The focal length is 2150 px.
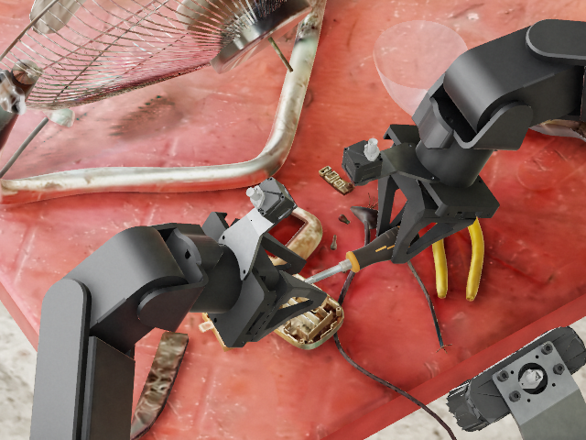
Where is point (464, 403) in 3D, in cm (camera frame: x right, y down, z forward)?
(11.1, 11.8, 138.2)

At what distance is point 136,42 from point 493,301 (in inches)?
18.69

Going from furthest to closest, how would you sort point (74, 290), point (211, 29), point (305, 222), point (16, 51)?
1. point (16, 51)
2. point (305, 222)
3. point (211, 29)
4. point (74, 290)

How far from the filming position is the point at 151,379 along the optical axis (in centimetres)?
189.5

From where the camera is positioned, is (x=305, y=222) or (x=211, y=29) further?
(x=305, y=222)

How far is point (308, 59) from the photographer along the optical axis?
212.8 centimetres

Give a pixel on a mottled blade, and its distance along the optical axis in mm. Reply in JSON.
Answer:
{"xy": [177, 346], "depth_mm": 1919}

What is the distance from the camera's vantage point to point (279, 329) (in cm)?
193.3

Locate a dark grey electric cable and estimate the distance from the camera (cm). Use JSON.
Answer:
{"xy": [428, 411], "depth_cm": 189.2}

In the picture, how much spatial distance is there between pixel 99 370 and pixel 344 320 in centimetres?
32.4

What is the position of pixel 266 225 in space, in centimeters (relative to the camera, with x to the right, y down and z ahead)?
(-2.1, 0.4, 174.7)

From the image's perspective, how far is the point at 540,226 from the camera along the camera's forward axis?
2.014 metres

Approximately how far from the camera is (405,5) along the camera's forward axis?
2.205 meters

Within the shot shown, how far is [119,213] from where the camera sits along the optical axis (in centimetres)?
202.7

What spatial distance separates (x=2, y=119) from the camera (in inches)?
73.46

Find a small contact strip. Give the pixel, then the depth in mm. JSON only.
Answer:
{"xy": [339, 186], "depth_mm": 2039}

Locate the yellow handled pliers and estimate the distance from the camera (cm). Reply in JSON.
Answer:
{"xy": [475, 237], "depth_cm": 199.2}

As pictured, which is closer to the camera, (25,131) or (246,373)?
(246,373)

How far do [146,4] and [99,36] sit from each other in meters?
0.126

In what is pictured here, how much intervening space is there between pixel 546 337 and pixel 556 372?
0.082ft

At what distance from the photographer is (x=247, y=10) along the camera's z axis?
1.869 m
